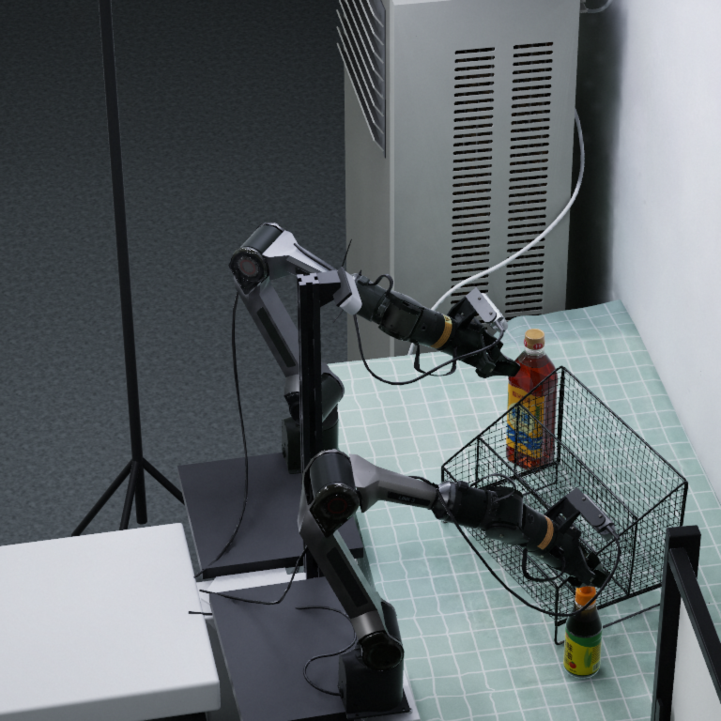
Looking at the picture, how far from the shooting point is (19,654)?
3777 millimetres

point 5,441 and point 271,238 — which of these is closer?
point 271,238

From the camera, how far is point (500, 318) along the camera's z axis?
3897mm

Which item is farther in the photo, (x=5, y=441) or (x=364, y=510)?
(x=5, y=441)

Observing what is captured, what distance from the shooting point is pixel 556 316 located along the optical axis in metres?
4.60

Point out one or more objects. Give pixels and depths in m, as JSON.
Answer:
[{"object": "black wire rack", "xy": [527, 486], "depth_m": 3.894}, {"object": "small dark seasoning bottle", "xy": [590, 626], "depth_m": 3.690}]

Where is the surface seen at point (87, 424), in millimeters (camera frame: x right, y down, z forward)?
(-617, 146, 5572)

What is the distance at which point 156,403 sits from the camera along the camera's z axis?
563.9 cm

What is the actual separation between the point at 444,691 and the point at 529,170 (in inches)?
45.37

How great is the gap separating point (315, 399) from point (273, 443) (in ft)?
5.89

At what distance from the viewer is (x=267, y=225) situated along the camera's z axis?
13.038 feet

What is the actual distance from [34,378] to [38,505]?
0.48 m

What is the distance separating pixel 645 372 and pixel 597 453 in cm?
26.5

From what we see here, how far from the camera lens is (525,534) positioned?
351.1 centimetres

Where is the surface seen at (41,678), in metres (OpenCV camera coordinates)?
(-0.483, 0.482, 3.733)

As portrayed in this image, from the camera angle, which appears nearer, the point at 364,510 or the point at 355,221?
the point at 364,510

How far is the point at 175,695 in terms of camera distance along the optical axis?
372.1 cm

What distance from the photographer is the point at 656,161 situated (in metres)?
4.28
